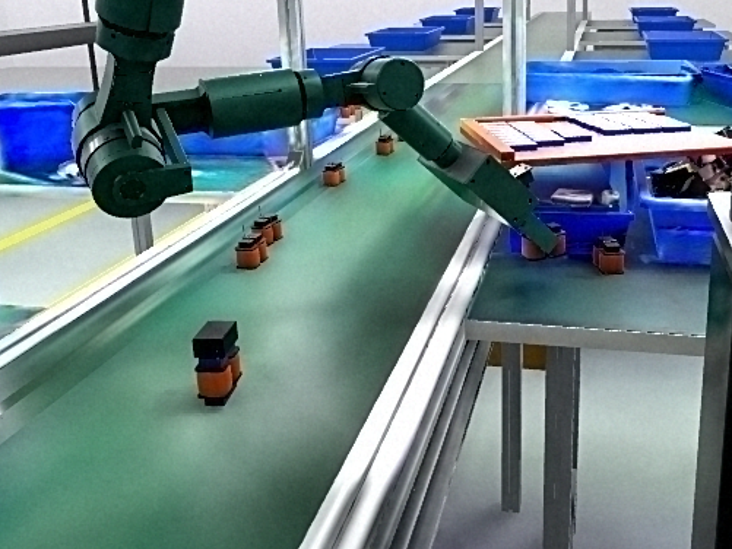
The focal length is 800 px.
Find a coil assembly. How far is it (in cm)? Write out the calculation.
Location: (216, 356)
Endpoints: (213, 321), (221, 405)
Apparent size = √((221 - 213)² + (405 - 321)²) = 84 px
Physical size ≈ 8.0 cm
Depth = focal length × physical size / apparent size = 800 × 8.0 / 84 = 76.2 cm
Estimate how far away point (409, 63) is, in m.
0.806
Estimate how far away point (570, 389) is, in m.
1.152
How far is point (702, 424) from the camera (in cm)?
64.7
